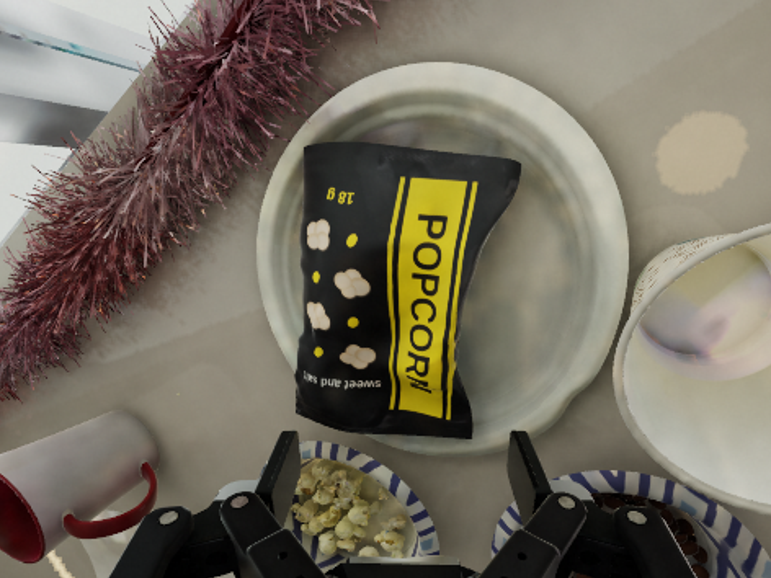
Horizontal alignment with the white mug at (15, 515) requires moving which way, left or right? left
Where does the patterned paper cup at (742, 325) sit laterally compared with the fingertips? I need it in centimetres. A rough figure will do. right 16
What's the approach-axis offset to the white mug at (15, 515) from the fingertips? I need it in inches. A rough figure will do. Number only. 5
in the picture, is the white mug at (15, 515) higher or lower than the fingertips lower
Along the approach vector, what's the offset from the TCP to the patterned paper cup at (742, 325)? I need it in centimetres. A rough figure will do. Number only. 4
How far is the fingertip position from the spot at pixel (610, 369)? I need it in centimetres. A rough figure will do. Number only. 13
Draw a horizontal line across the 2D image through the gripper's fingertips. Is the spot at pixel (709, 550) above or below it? below
